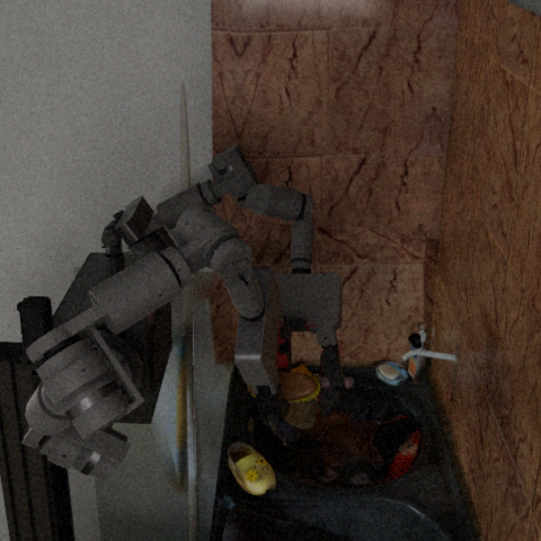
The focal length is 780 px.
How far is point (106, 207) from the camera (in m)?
2.154
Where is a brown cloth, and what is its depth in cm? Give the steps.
Pixel: (338, 428)
Edge pixels: (302, 431), (403, 446)
Size in pixels = √((403 - 302)² + (446 - 431)²) = 102 px
Actual size ≈ 28.1 cm
Depth = focal length × actual size / size in pixels = 780 × 28.1 / 102 = 214.9 cm
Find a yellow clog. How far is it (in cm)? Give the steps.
Pixel: (246, 457)
Edge pixels: (235, 478), (264, 459)
Size in pixels = √((264 - 235)² + (478 - 459)²) = 35 px
Actual size ≈ 8.2 cm
Depth = focal length × actual size / size in pixels = 780 × 8.2 / 35 = 182.7 cm
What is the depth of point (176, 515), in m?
2.646
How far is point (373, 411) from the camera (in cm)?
222.5
